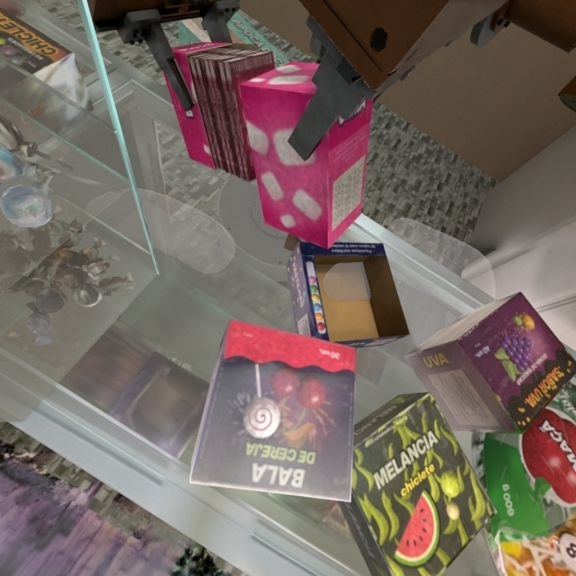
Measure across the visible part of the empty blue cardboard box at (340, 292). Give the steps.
Physical size ≈ 13.1 cm
Opposite edges: (291, 300), (395, 285)
Size in pixels = √((395 − 291)² + (300 − 285)²) = 105 px
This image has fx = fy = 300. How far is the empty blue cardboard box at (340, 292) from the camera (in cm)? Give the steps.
Depth = focal length × physical size / size in pixels = 300 × 13.1 / 105 = 37.4 cm
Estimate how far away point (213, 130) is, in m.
0.304
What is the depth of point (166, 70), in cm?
28.3
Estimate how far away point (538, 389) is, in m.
0.322
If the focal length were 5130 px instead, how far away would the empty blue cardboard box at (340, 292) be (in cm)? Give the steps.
Depth = focal length × physical size / size in pixels = 5130 × 13.1 / 105 = 640.0 cm
